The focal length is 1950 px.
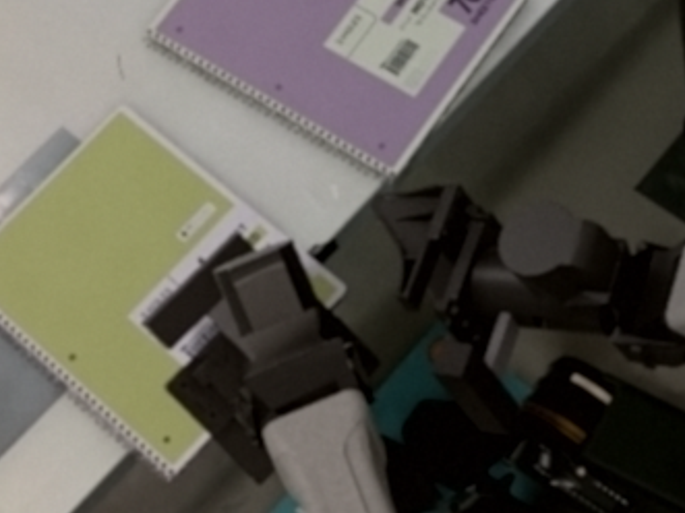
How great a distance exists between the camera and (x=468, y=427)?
2197mm

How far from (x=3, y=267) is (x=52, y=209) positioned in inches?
2.45

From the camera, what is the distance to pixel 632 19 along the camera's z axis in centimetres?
244.0

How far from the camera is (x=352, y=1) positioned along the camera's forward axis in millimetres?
1648

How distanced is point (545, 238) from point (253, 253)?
19.8cm

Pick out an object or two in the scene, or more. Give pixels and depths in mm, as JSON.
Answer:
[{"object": "purple notebook", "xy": [373, 36], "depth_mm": 1632}]

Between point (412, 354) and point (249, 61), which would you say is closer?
point (249, 61)

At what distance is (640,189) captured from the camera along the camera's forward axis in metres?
2.351

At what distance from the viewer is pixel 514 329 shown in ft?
4.627

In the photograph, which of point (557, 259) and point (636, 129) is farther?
point (636, 129)

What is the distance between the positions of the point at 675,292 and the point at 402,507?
91.1 centimetres

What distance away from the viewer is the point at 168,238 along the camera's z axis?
158.8 cm

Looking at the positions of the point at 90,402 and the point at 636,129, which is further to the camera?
the point at 636,129

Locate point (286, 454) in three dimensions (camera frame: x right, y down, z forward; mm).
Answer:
(-33, 118, 1170)

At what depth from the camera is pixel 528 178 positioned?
7.803ft

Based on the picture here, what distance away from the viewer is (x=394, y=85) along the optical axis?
1.611m

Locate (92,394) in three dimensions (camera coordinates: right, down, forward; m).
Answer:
(-0.197, 0.108, 1.547)

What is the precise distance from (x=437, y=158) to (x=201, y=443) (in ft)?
3.133
